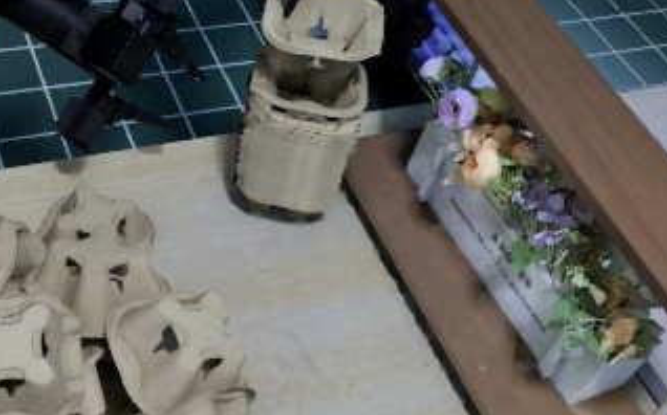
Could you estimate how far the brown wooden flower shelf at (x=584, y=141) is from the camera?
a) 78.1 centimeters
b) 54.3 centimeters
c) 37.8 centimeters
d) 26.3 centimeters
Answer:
a
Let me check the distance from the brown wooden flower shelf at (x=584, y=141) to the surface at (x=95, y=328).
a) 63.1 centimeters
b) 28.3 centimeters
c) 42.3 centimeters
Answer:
c
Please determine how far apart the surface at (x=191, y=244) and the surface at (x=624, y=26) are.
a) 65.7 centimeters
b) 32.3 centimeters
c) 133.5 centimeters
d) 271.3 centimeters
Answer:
c
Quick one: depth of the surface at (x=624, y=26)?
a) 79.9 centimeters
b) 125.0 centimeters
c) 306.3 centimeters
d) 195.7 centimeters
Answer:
d
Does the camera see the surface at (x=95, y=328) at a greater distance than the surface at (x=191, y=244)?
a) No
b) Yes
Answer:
a
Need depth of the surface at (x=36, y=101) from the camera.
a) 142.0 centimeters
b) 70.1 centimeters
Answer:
a
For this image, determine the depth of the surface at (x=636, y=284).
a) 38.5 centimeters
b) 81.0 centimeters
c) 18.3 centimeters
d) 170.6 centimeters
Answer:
b
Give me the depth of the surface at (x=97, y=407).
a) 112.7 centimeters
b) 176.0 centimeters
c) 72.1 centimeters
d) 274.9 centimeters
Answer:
c
